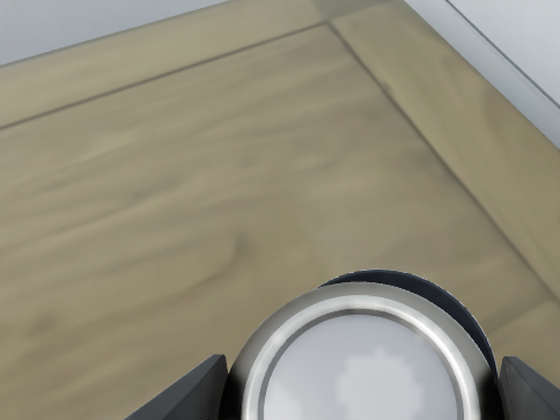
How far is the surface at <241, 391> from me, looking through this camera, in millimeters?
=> 100 mm.
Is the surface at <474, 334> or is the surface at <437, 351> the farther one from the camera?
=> The surface at <474, 334>.
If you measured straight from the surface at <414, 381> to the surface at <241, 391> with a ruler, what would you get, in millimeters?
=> 37 mm.
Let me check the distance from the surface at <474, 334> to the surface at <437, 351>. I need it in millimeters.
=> 27 mm.
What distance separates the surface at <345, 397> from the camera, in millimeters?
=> 95 mm.
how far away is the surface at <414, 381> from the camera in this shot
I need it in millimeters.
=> 95 mm.
